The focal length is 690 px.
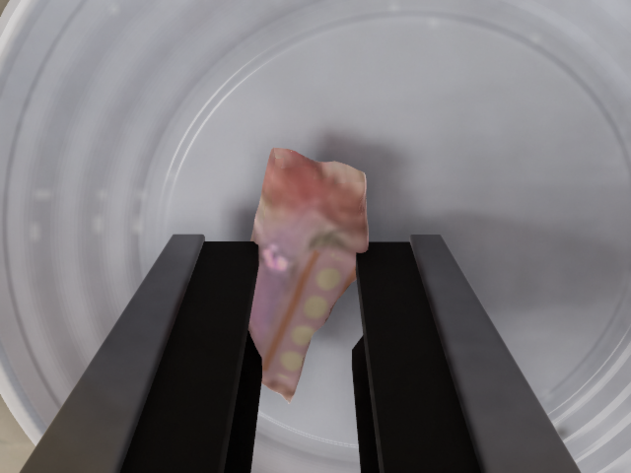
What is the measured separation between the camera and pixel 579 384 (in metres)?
0.12

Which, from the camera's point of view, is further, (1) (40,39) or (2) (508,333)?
(2) (508,333)

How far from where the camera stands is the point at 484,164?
0.10m

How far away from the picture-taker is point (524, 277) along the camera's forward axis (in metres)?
0.11

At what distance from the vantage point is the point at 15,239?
0.10 m

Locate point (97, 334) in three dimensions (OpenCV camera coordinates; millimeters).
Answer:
(-35, 16, 110)

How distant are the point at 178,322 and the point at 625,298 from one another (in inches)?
2.99

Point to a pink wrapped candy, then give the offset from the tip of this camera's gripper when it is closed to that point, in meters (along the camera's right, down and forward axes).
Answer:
(297, 240), offset (-0.001, -0.010, -0.006)

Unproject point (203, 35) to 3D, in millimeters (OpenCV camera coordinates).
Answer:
(-15, -27, 94)

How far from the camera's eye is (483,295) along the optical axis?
11.2 centimetres

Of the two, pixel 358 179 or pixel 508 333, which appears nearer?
pixel 358 179

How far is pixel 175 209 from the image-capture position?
0.11 m

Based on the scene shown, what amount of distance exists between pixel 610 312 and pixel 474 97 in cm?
4.4

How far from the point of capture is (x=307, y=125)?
101 millimetres

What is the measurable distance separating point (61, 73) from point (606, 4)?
0.238 feet

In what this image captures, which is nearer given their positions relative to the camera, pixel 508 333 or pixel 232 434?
pixel 232 434

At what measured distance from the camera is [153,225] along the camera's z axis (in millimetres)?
108
